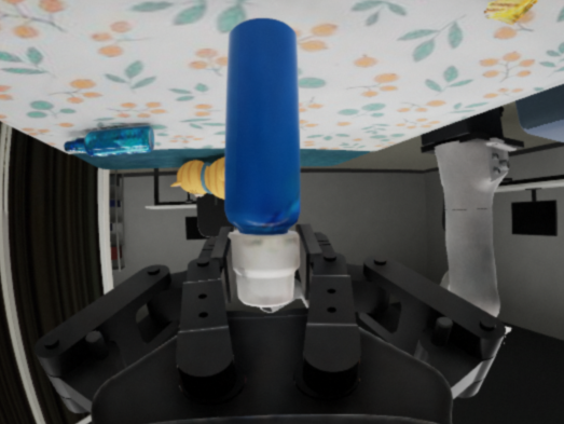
- Where along the depth axis is the feathered toy seen at (516,3), counting from the camera, in cm? Roughly is fine.
= 11
- Where along the depth axis is the blue bottle seen at (260,206), counting from the camera, in cm? Roughly is fine.
= 13
- Where along the depth axis is the yellow plush toy seen at (195,175), counting from the camera, in cm? Roughly is fine.
= 69
- Where along the depth axis is the spot at pixel (92,90), counting from the camera, in cm? Roughly is fine.
= 27
- Where along the depth axis is the spot at pixel (297,272), counting from the camera, in cm? Roughly is fine.
= 100
- Where along the depth axis is the spot at pixel (67,97), counting from the camera, in cm? Roughly is fine.
= 28
- Is the spot at pixel (210,302) farther from the camera than the spot at pixel (255,181), or is it the other way around?
= spot at pixel (255,181)
- I'd like the distance from the camera to the spot at pixel (186,141). (Unit: cm) Roughly is fine.
= 55
